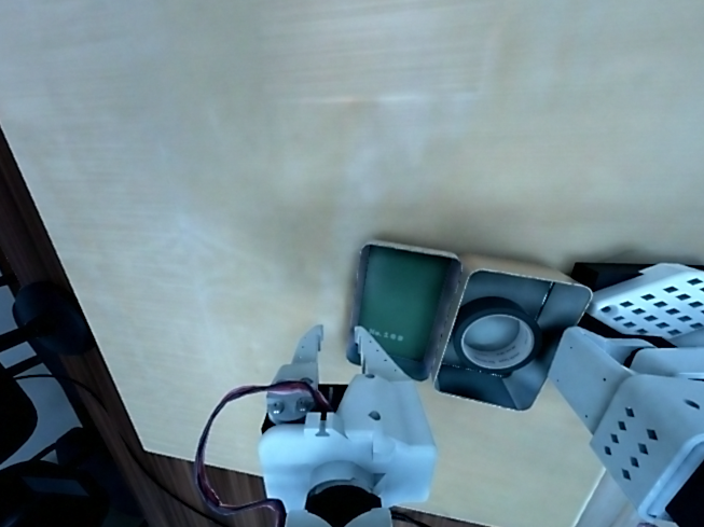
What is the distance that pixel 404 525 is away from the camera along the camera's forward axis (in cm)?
34.9

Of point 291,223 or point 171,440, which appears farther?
point 171,440

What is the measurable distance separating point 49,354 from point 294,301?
119.8 centimetres

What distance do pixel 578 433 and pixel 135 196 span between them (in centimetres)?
48.0

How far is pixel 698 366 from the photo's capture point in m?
0.125

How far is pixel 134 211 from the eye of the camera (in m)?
0.237

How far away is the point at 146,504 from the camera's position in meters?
0.475

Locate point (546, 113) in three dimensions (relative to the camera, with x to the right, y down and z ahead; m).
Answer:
(0.123, -0.094, 0.163)

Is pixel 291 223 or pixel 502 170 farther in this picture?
pixel 291 223

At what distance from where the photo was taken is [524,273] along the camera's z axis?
163 mm

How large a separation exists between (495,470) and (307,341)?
27.9 centimetres

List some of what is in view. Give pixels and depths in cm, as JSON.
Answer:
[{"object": "cord", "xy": [420, 526], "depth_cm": 32.1}]

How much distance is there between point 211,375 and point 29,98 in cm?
31.8

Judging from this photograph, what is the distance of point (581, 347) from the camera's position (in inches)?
5.43

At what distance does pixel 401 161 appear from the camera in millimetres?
185

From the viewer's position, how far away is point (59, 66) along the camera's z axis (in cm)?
20.6

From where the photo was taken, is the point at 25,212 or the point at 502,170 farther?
the point at 25,212

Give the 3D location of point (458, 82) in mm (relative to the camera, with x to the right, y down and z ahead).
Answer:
(68, -116, 166)
